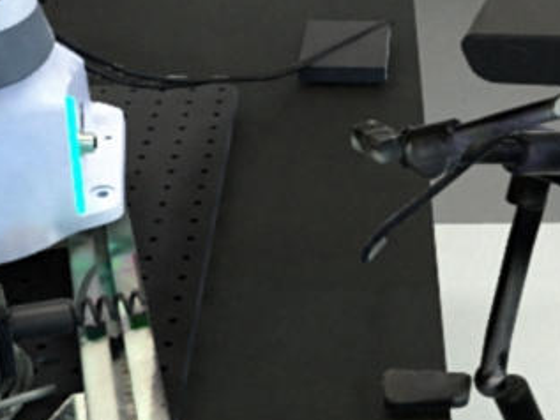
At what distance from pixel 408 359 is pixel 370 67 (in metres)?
0.409

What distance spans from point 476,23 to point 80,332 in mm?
315

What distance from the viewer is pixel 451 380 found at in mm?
785

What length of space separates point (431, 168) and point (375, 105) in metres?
0.543

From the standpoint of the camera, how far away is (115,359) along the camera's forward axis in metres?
0.770

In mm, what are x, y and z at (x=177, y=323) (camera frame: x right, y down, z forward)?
(-62, 69, 844)

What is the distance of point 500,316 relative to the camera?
754 millimetres

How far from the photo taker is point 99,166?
2.995ft

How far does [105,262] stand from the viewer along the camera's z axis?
0.862 m

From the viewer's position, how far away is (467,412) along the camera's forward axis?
200.4 cm

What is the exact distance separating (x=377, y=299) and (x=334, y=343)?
0.056m

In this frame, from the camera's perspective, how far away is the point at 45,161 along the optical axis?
82.9cm

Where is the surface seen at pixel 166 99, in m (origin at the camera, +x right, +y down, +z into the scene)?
(-0.094, -0.092, 1.139)

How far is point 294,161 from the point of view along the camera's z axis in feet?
3.495

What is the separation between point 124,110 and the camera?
3.688ft

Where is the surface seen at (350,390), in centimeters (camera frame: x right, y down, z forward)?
(4.2, 10.6, 80.3)

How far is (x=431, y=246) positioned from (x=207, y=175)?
0.599 ft

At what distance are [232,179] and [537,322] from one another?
1255mm
